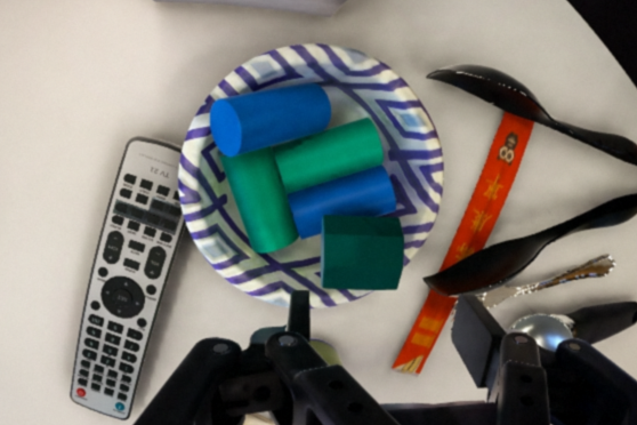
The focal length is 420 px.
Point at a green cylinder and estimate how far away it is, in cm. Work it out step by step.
Position in the image: (306, 154)
Opposite edges: (278, 170), (379, 138)
Size in the image = sqrt((379 - 278)^2 + (170 - 138)^2) = 106 px
Physical size: about 5.9 cm
Distance = focal length * physical size / size in the image = 420 * 5.9 / 106 = 23.4 cm
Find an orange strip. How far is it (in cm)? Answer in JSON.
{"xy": [511, 147], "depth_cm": 27.2}
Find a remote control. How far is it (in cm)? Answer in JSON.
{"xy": [146, 254], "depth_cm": 24.4}
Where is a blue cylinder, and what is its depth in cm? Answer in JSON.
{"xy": [307, 101], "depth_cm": 21.1}
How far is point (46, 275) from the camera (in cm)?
25.9
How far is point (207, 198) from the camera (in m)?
0.230
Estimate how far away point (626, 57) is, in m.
1.026
